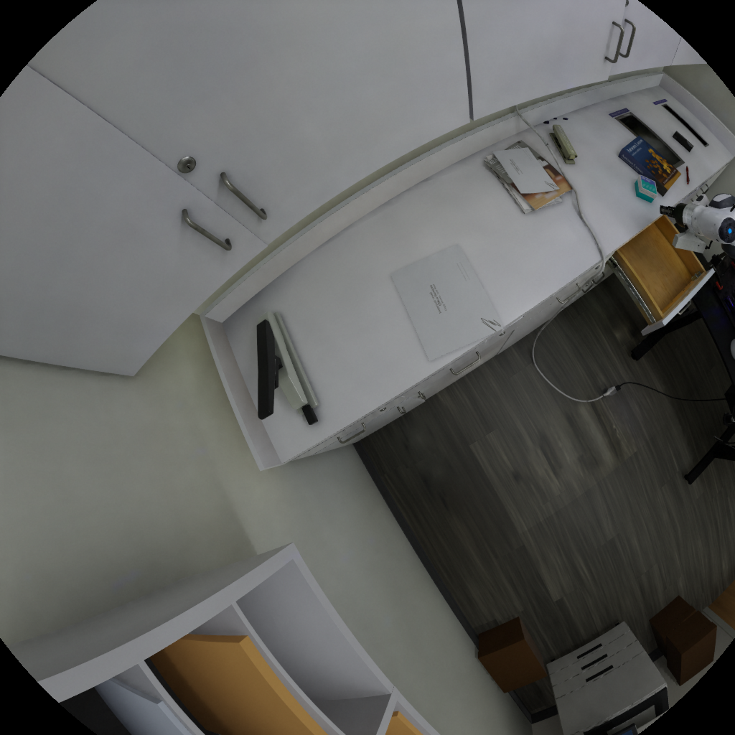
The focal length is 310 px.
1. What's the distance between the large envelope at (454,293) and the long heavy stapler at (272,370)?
563 mm.
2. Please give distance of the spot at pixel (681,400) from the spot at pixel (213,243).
2374 mm.
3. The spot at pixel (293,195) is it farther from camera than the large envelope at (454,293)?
No.
